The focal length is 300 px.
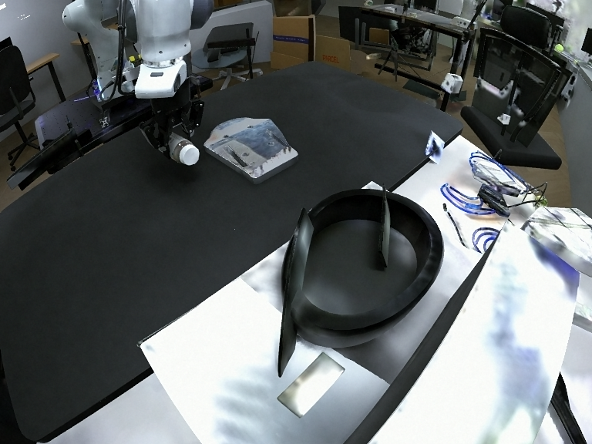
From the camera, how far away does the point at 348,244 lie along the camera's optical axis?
0.387 m

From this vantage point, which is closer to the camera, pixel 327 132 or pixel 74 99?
pixel 327 132

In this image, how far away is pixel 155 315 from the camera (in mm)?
419

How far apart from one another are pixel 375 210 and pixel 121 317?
425 mm

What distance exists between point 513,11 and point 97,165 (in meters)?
1.693

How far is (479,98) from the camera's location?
1.355 metres

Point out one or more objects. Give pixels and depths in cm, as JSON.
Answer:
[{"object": "office chair", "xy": [529, 73], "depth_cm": 99.4}, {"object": "silver metal plate", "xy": [240, 136], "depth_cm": 70.6}, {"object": "black coiled strap", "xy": [368, 280], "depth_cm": 34.7}]

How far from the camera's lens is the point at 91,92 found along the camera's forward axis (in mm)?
1083

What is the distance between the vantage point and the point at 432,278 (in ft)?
0.941

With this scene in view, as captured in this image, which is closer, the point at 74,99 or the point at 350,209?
the point at 350,209

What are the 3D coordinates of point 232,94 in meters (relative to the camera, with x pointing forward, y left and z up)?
(0.917, 0.209, 0.420)

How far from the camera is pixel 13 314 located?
0.391 meters

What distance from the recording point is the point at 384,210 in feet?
1.168

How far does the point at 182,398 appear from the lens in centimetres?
26.7

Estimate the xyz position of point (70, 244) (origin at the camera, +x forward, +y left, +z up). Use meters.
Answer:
(0.509, 0.473, -0.048)

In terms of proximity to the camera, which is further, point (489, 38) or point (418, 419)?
point (489, 38)

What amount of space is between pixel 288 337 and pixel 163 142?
441mm

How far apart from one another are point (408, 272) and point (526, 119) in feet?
3.857
